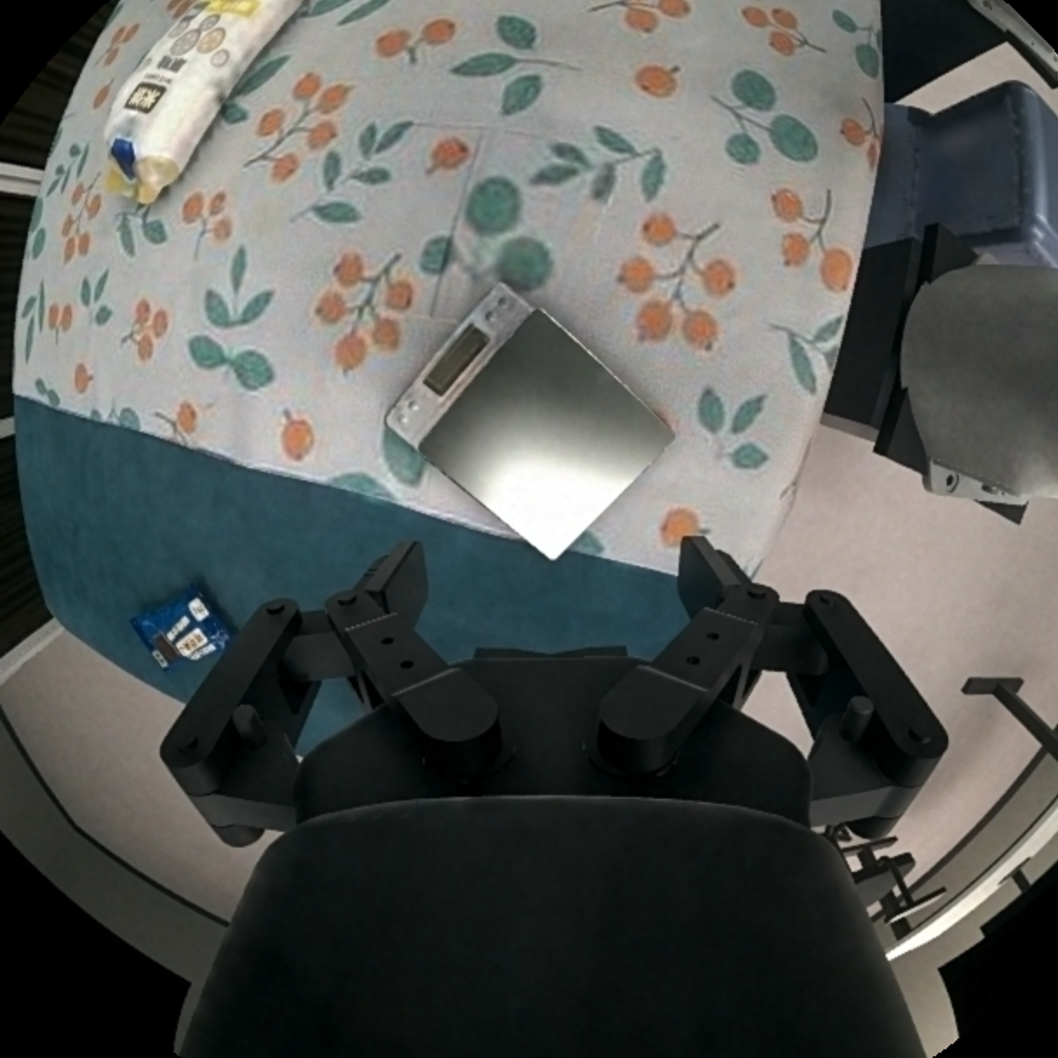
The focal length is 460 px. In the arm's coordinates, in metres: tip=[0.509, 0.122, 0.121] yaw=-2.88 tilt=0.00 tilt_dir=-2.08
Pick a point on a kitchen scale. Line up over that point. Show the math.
Kitchen scale: at (515, 362)
Going straight down, the gripper lands at: (552, 485)
Gap right in the image ≈ -0.017 m
Gap up in the image ≈ 0.064 m
Image right, in the arm's axes = (cos(yaw), sin(yaw)) = (cos(-2.88), sin(-2.88)) = (-0.966, -0.259)
Image up, in the arm's axes = (-sin(yaw), cos(yaw)) = (0.259, -0.966)
Move = gap right × image right + gap up × image up = -0.017 × (-0.966, -0.259) + 0.064 × (0.259, -0.966) = (0.033, -0.057) m
Goal = tip + move = (0.509, 0.122) + (0.033, -0.057) = (0.542, 0.065) m
Distance to move = √(0.033² + (-0.057)²) = 0.066 m
Lined up already (within 0.02 m)? 0.066 ≥ 0.02, so no
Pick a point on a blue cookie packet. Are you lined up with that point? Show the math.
Blue cookie packet: at (167, 627)
Going straight down, the gripper lands at: (552, 485)
Gap right in the image ≈ -0.309 m
Gap up in the image ≈ -0.108 m
Image right, in the arm's axes = (cos(yaw), sin(yaw)) = (cos(-2.88), sin(-2.88)) = (-0.966, -0.259)
Image up, in the arm's axes = (-sin(yaw), cos(yaw)) = (0.259, -0.966)
Move = gap right × image right + gap up × image up = -0.309 × (-0.966, -0.259) + (-0.108) × (0.259, -0.966) = (0.271, 0.184) m
Goal = tip + move = (0.509, 0.122) + (0.271, 0.184) = (0.780, 0.306) m
Distance to move = √(0.271² + 0.184²) = 0.328 m
Lined up (within 0.02 m)? 0.328 ≥ 0.02, so no
